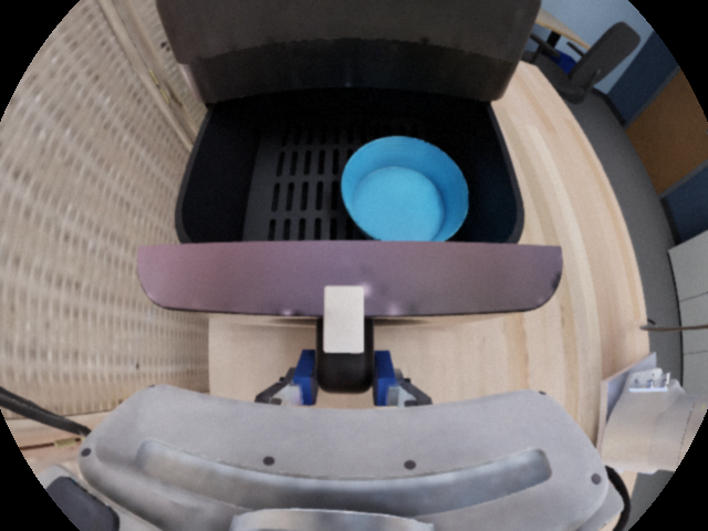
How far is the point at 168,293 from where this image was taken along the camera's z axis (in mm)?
134

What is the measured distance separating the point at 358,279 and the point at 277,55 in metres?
0.165

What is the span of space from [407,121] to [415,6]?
19.5cm

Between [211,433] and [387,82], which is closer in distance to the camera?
[211,433]

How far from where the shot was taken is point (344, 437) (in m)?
0.080

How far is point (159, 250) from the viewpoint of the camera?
14.1cm

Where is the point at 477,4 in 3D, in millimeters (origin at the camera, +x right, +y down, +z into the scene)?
(79, -166, 95)

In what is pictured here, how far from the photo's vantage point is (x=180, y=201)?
0.168 metres

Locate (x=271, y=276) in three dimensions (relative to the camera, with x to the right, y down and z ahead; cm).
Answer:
(-4.4, 0.6, 13.7)

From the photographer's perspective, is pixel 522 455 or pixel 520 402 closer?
pixel 522 455

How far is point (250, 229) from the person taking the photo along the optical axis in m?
0.261

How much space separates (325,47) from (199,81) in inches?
4.02

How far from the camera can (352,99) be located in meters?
0.275

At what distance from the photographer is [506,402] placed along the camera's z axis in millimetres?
90

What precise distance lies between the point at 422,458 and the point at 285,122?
353 mm

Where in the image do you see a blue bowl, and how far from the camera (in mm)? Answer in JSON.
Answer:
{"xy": [417, 204], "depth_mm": 263}

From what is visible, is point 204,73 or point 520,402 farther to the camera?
point 204,73

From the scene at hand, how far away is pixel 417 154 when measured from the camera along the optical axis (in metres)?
0.250
